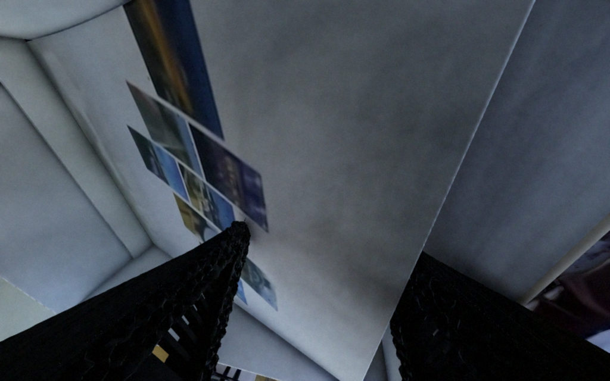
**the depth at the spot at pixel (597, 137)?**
About 3.4 centimeters.

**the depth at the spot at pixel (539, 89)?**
About 4.4 centimeters.

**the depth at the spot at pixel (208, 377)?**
About 6.9 centimeters.

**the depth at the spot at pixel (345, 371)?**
About 11.2 centimeters.

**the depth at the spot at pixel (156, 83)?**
About 9.0 centimeters.

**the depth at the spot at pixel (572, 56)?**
About 3.8 centimeters.

